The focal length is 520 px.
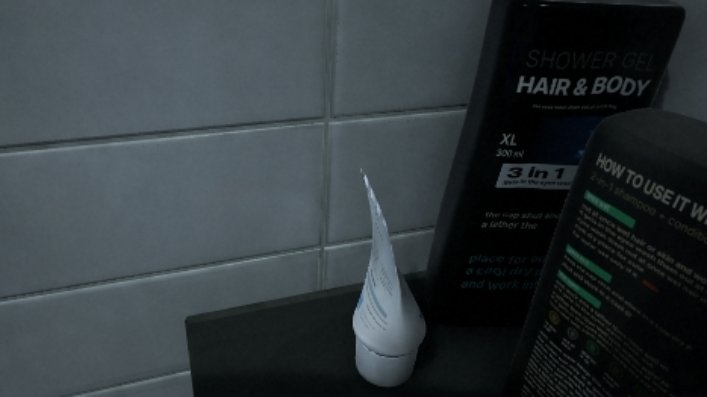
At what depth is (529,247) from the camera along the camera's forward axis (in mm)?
244

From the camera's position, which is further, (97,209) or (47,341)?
(47,341)

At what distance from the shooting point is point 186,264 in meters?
0.254

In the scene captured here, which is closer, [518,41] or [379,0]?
[518,41]

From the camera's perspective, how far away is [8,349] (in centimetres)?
24.5

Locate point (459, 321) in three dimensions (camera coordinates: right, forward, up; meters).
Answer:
(0.055, 0.270, -0.065)

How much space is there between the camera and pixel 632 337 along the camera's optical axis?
6.41 inches

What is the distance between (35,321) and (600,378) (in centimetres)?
24.5

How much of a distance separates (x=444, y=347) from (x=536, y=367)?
0.064 m

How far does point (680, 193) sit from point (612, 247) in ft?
0.092

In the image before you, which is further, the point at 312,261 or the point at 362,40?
the point at 312,261

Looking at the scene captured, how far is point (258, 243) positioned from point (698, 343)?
0.187 metres

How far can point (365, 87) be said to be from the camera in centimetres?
23.7

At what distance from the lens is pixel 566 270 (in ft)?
0.591

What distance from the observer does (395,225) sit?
0.288 m

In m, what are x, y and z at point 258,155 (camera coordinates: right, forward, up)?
(-0.044, 0.236, 0.020)

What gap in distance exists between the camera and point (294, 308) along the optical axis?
0.278 meters
